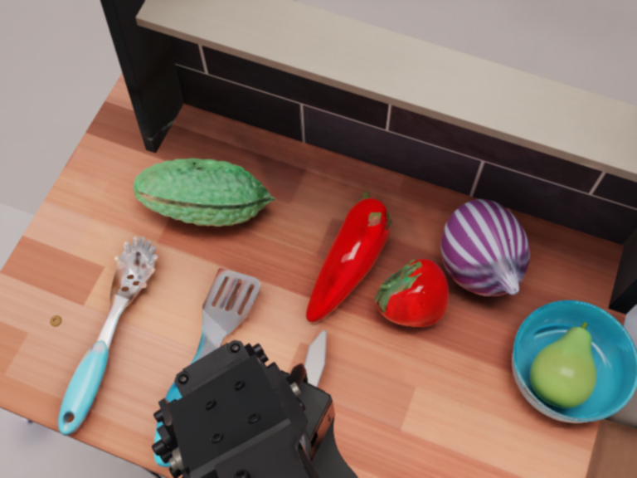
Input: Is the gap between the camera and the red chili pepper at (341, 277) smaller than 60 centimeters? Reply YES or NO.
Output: YES.
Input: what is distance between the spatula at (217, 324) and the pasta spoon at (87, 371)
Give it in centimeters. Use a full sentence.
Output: The pasta spoon at (87, 371) lies at a distance from the spatula at (217, 324) of about 8.4 centimeters.
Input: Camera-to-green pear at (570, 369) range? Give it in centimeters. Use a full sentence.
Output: The camera is separated from the green pear at (570, 369) by 43.8 centimeters.
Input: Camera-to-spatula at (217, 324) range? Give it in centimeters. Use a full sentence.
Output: From the viewpoint of this photo, the spatula at (217, 324) is 49.0 centimeters away.
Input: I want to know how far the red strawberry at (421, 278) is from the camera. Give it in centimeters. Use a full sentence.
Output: Measured from the camera, the red strawberry at (421, 278) is 46.0 centimeters away.
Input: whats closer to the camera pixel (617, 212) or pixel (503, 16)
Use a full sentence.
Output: Of pixel (617, 212) and pixel (503, 16), the shallower in depth is pixel (617, 212).
